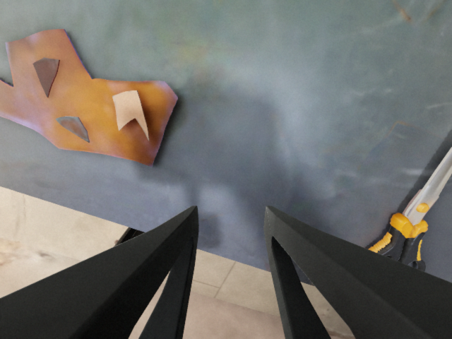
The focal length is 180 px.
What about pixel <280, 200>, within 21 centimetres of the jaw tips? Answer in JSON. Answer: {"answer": true}
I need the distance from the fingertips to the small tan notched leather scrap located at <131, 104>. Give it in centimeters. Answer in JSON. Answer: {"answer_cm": 12.1}
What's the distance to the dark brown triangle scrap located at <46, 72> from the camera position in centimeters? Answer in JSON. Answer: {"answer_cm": 13.9}
